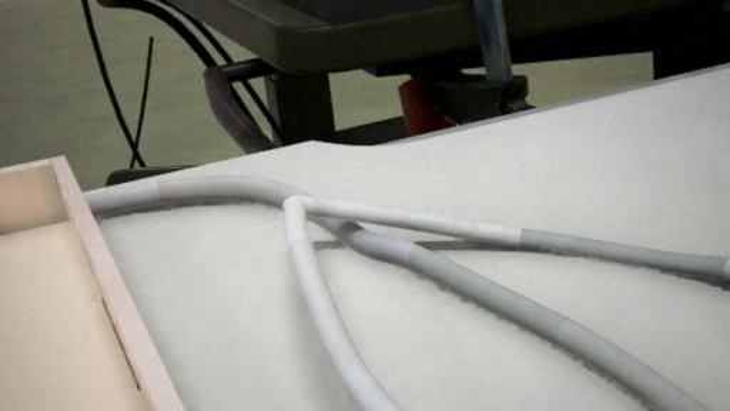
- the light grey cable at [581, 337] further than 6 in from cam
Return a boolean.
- true
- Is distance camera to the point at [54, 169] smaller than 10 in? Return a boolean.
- false
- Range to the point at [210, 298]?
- 14.6 in
